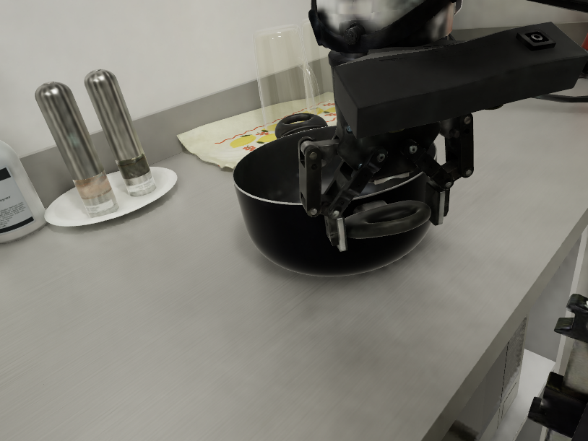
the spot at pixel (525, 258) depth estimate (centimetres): 44
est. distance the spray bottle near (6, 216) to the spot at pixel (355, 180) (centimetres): 61
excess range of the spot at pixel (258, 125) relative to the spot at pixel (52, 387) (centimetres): 64
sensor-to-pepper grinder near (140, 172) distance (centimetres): 75
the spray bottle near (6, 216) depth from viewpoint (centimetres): 67
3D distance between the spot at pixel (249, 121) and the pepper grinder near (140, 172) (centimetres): 38
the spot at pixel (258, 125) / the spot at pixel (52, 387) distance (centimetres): 77
